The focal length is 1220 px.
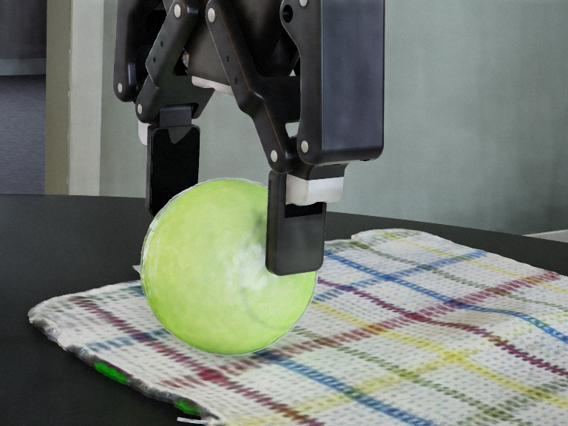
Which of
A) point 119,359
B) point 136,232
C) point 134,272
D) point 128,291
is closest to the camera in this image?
point 119,359

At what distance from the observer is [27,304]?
53.2 cm

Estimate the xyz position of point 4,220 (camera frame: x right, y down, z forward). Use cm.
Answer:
(-15.3, 0.4, 66.4)

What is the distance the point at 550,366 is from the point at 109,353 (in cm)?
17.4

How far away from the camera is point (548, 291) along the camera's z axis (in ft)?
1.902

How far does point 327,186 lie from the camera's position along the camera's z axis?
1.374 ft

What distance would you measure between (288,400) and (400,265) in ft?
0.593

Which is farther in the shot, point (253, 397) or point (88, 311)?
point (88, 311)

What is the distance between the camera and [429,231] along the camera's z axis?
0.696 meters

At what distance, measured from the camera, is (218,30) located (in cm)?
43.3

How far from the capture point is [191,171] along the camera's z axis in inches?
20.12

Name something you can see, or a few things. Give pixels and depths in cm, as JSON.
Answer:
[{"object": "tennis ball", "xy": [225, 223], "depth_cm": 44.6}]

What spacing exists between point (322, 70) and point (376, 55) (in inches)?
0.88

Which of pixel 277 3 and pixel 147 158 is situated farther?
pixel 147 158

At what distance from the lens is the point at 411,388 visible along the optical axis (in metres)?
0.456

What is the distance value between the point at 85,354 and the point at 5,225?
0.207 metres

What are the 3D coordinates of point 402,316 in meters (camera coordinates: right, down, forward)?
(0.052, 0.045, 0.534)

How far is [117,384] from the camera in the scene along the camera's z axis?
450 mm
